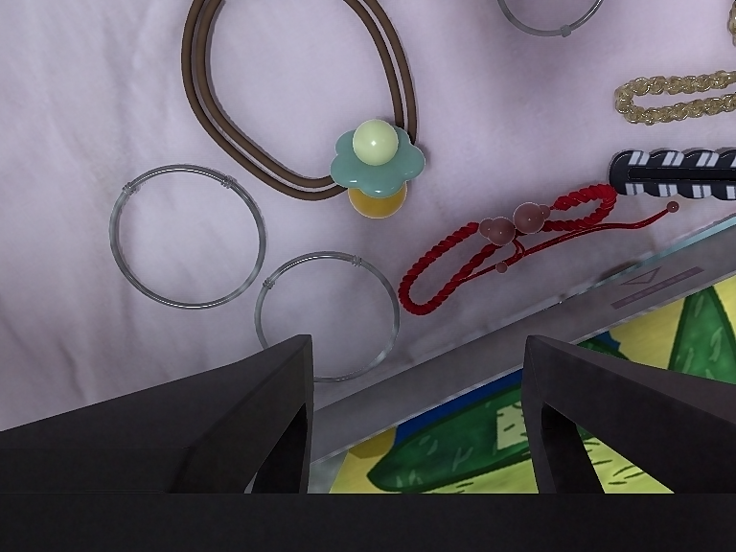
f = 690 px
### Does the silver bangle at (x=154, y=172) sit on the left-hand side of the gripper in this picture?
Yes

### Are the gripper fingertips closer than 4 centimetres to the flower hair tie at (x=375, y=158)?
No

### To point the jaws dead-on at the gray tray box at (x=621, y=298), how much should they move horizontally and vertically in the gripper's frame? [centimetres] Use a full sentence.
To line the gripper up with the gray tray box at (x=621, y=298) in its own frame, it should move 6.1 centimetres to the right and 1.5 centimetres down.

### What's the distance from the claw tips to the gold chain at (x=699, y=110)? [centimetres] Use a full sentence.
The straight-line distance between the gripper tips and the gold chain at (x=699, y=110) is 12.2 centimetres.

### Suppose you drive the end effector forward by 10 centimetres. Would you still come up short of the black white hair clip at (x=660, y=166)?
No

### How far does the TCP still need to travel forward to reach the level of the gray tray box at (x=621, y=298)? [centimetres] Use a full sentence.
The fingertips would draw even with the gray tray box at (x=621, y=298) after a forward move of 6.2 centimetres.

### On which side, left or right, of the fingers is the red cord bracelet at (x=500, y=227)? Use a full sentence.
With the gripper as reference, the red cord bracelet at (x=500, y=227) sits to the right.

